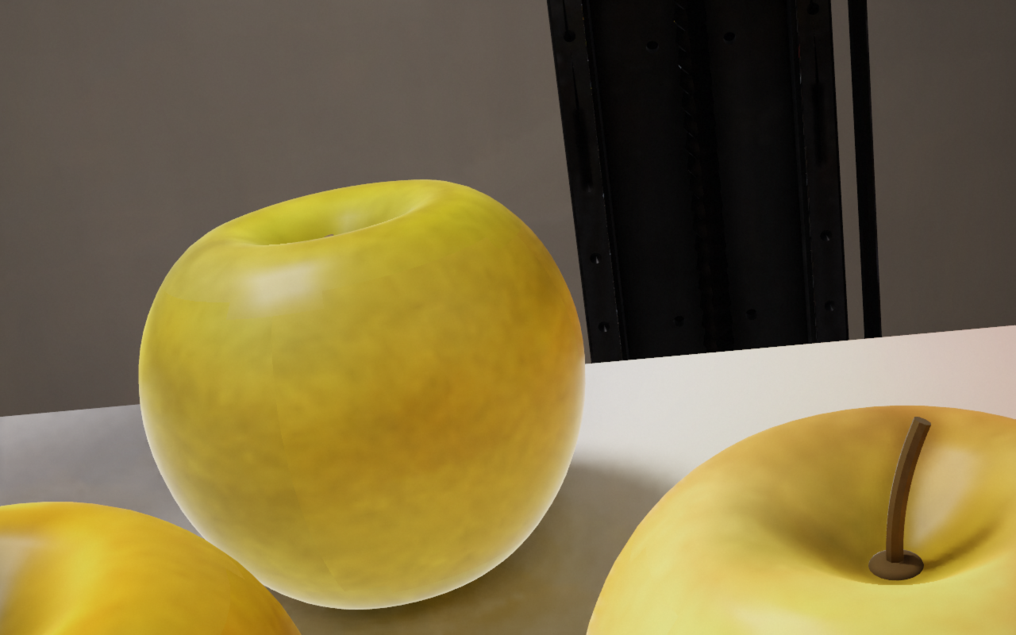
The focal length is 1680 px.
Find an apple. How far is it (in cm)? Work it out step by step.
Pixel: (398, 346)
Edge pixels: (149, 443), (584, 350)
Apparent span = sqrt((584 - 149)**2 + (443 - 350)**2) = 445 px
Actual span ~ 7.4 cm
Distance = focal length * actual span / apparent span = 1680 * 7.4 / 445 = 27.9 cm
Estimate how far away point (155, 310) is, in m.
0.284
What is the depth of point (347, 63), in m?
1.411
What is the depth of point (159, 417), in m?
0.277
